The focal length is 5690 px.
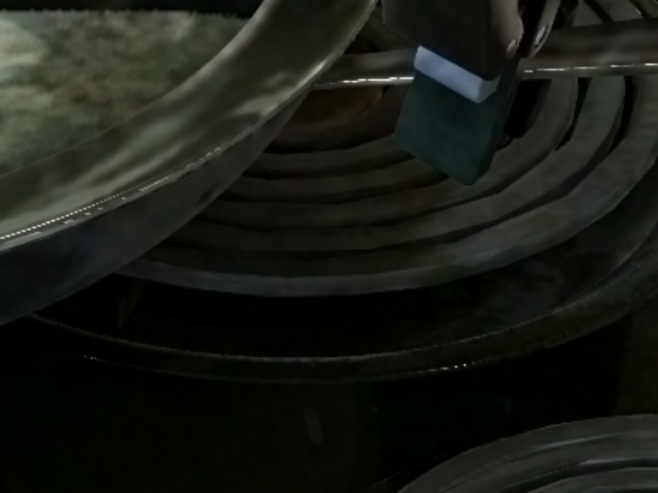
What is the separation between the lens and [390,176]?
4.353ft

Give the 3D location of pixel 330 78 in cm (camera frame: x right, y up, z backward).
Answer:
(0.0, 3.7, -125.7)

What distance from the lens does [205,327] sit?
1342 millimetres

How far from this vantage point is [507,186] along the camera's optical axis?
1.330 meters

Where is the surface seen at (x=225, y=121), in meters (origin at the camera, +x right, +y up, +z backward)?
(-0.022, 0.027, -1.231)

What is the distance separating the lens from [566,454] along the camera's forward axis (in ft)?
4.041

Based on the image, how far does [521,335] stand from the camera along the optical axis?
129.5 centimetres

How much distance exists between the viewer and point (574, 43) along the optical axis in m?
1.231

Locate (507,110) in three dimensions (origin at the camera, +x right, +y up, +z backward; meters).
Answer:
(0.039, 0.029, -1.231)

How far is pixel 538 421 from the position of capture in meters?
1.269

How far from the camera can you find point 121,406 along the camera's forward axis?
4.155ft

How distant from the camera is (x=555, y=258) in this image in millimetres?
1371

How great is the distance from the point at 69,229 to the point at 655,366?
159 millimetres
